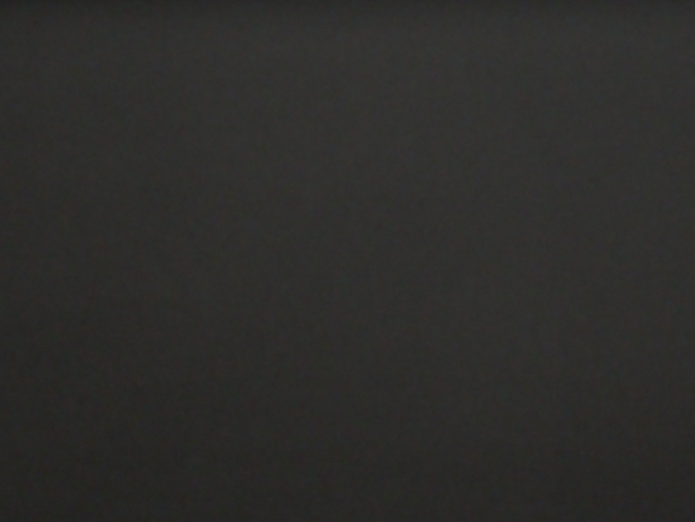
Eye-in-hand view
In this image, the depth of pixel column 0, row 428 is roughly 6 cm.
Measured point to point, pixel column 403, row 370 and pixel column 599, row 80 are 2 cm apart.
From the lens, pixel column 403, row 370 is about 6 cm away.
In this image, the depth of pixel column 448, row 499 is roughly 6 cm.
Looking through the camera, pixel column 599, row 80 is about 5 cm away.
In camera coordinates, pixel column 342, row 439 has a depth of 6 cm.
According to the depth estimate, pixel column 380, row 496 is 6 cm from the camera.
